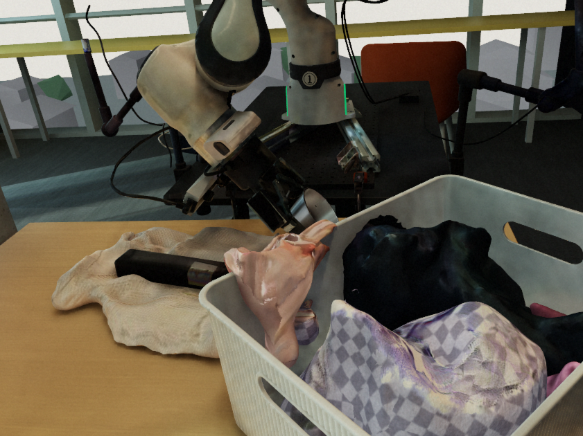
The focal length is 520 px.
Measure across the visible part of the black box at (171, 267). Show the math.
True span ≈ 4.7 cm
Opposite edges: (169, 284), (173, 254)
Span in the image = √((173 − 169)² + (284 − 254)²) = 30 px
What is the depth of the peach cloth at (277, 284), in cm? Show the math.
True span ≈ 8.4 cm
Opposite edges: (227, 269), (307, 293)
Span in the image = √((307 − 227)² + (293 − 269)²) = 84 px
Depth = focal length × true span ÷ span in the image = 520 × 8.4 ÷ 84 = 52.0 cm
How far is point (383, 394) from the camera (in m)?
0.418
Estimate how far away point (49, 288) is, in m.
0.803
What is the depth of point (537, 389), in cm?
43.1
